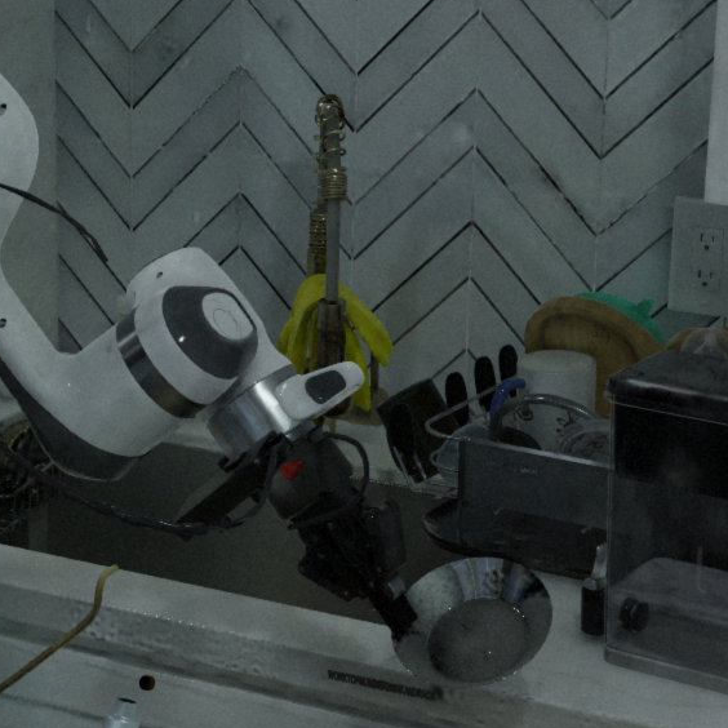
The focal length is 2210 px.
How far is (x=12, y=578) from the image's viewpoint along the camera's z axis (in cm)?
209.0

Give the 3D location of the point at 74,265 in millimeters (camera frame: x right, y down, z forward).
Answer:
(-359, -122, 2744)

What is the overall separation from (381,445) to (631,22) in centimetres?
55.3

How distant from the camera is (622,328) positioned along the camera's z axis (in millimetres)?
2270

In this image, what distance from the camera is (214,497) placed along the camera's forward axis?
5.715ft

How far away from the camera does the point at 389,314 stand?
256.2cm

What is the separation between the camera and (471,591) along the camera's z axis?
1.831 meters

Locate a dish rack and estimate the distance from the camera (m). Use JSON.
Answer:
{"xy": [553, 515], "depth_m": 2.101}

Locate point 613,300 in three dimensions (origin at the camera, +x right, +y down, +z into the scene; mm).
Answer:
(262, -67, 2318)

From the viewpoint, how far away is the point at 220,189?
2625 mm

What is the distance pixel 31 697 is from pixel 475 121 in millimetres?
812

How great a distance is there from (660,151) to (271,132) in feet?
1.556

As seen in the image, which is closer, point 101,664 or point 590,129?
point 101,664

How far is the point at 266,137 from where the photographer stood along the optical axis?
2581 mm

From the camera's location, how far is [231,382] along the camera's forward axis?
173.3cm

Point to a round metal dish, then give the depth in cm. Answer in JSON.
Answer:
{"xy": [462, 621], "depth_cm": 181.7}

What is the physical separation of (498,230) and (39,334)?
0.840m

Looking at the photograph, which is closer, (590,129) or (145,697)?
(145,697)

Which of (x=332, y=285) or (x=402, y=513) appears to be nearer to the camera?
(x=332, y=285)
